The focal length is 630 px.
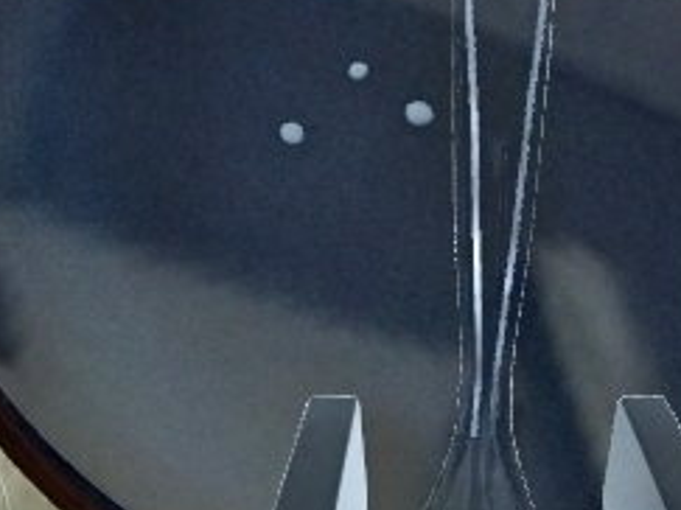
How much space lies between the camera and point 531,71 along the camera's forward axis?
7.2 centimetres

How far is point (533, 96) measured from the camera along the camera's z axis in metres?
0.073

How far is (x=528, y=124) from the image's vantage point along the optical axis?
0.074 meters

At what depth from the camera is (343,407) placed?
8.7 centimetres

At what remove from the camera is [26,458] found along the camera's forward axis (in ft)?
0.338

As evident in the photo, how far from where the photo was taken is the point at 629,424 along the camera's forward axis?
0.255 ft
